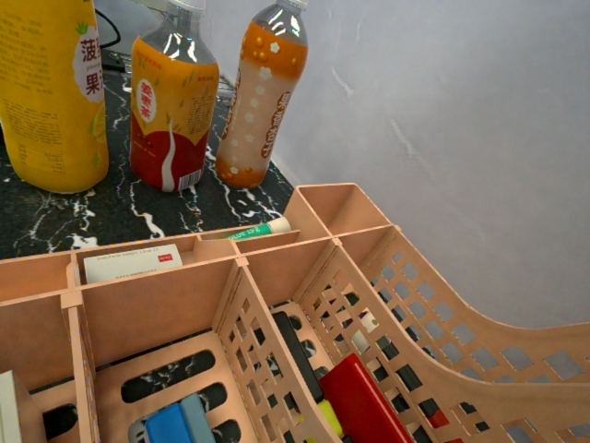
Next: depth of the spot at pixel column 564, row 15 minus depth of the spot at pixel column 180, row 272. Along the viewing axis, the spot at pixel column 564, row 15 lies beyond the spot at pixel column 180, row 272 by 6.7cm.
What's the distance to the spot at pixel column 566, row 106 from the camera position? From the viewpoint of this photo, the spot at pixel column 566, row 106 is 21.9cm away.
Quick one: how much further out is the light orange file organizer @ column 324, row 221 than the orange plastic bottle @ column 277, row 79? Depth-wise, the light orange file organizer @ column 324, row 221 exceeds the orange plastic bottle @ column 277, row 79 by 4.7cm.
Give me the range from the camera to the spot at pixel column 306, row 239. Relative to the camera, the spot at pixel column 306, row 239 sits at a depth of 24.3cm.
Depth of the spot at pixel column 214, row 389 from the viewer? The distance from the camera to the spot at pixel column 214, row 389 comes out to 19.2cm.
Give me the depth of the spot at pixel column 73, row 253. In this image, the depth of the spot at pixel column 73, row 253 is roughly 17.9cm.
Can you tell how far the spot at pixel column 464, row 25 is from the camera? The distance between the lens and the spot at pixel column 464, row 25 is 26.5cm.
